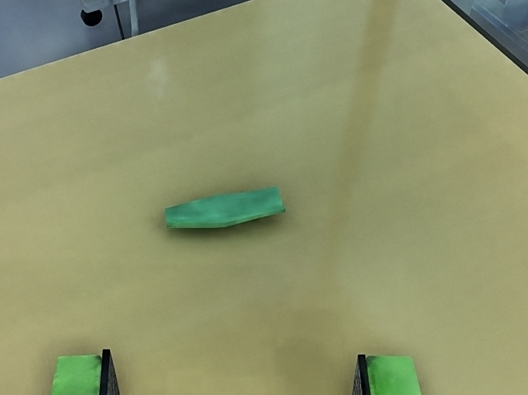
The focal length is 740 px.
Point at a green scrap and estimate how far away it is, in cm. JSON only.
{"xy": [219, 206], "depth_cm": 15.4}
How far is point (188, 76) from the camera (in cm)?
18.5
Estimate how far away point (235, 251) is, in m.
0.152
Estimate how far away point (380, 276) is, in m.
0.148
